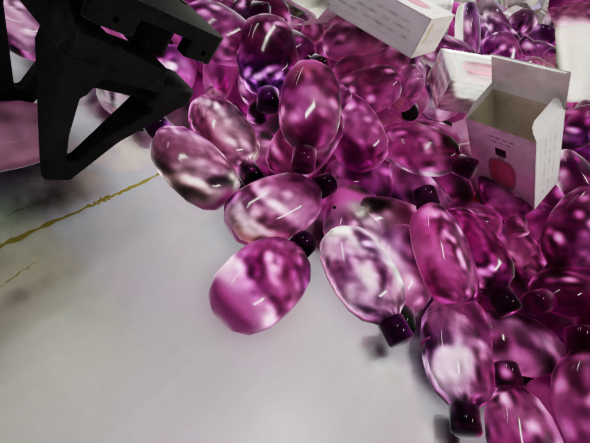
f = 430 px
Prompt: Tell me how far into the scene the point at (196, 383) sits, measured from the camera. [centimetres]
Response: around 18cm

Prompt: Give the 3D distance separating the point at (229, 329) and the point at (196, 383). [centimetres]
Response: around 3cm

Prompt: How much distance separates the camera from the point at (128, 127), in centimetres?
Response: around 20cm

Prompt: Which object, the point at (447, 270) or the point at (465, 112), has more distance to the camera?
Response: the point at (465, 112)

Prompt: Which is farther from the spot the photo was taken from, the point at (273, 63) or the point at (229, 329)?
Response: the point at (273, 63)

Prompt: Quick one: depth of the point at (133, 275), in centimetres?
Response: around 20cm

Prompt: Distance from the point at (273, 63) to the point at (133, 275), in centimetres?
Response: around 16cm

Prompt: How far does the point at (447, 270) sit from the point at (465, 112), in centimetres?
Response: around 19cm

